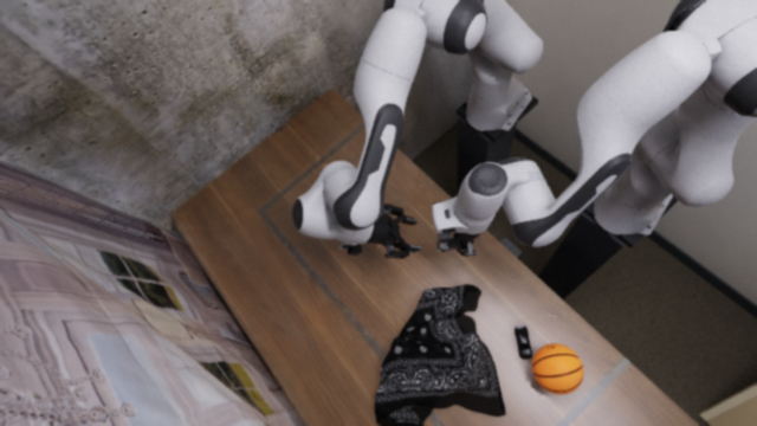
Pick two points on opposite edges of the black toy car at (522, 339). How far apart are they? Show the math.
Physical span ≈ 8.6 cm
Endpoints: (520, 325), (526, 359)
Span in pixels = √((526 - 520)² + (359 - 325)²) = 35 px
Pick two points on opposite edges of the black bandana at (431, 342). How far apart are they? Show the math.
Physical span ≈ 30.1 cm
Endpoints: (425, 289), (439, 408)
Span in pixels = √((439 - 425)² + (408 - 289)²) = 120 px
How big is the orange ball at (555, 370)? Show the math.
Physical span ≈ 11.3 cm
Endpoints: (541, 385), (574, 352)
Span in pixels = √((574 - 541)² + (385 - 352)²) = 47 px
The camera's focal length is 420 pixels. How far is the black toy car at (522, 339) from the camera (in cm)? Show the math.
Distance from the camera = focal length × physical span / span in pixels = 420 × 8.6 / 35 = 103.2 cm
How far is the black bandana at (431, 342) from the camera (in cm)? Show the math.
Distance from the camera = focal length × physical span / span in pixels = 420 × 30.1 / 120 = 105.3 cm
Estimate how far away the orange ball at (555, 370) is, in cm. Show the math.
Distance from the camera = focal length × physical span / span in pixels = 420 × 11.3 / 47 = 101.0 cm
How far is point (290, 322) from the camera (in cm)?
124.7
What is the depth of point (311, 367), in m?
1.186
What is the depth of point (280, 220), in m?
1.387
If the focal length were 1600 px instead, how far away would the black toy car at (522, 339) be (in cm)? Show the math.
Distance from the camera = focal length × physical span / span in pixels = 1600 × 8.6 / 35 = 393.1 cm
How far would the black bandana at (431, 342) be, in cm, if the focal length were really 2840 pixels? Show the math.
Distance from the camera = focal length × physical span / span in pixels = 2840 × 30.1 / 120 = 712.4 cm
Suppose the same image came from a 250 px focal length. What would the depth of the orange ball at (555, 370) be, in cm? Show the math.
Distance from the camera = focal length × physical span / span in pixels = 250 × 11.3 / 47 = 60.1 cm
